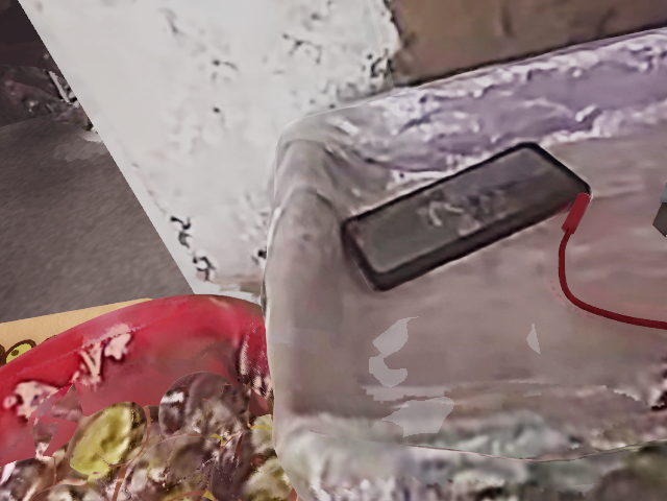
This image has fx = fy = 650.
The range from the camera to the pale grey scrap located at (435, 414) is 13.5 inches.
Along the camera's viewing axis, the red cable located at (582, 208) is 16.5 inches out.
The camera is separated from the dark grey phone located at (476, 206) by 17.8 inches.
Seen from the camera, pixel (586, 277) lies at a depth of 15.2 inches.
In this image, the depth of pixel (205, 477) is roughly 18.8 inches.
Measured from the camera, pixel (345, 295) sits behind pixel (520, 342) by 2.5 inches.
